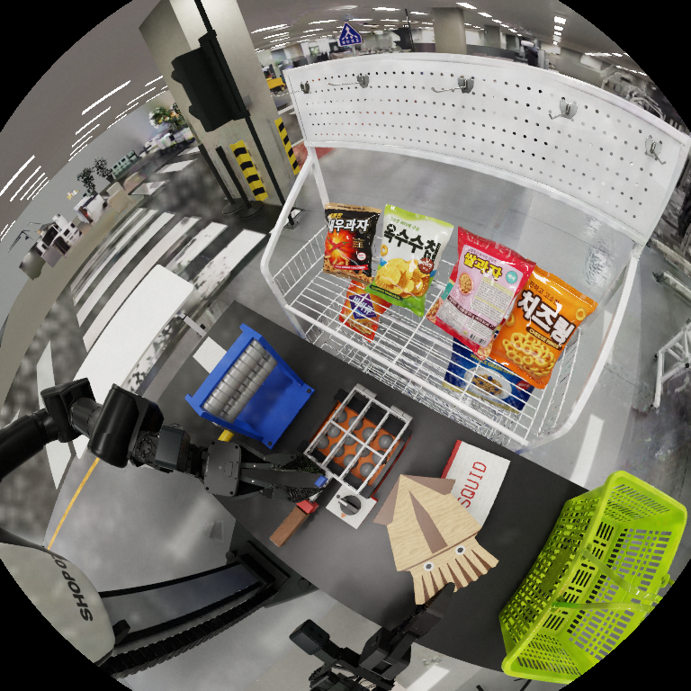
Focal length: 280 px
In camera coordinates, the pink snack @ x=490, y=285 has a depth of 19 inches.
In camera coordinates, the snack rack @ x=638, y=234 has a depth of 9 inches.
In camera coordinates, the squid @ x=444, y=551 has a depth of 11 inches.
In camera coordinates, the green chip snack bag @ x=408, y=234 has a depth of 22 inches.
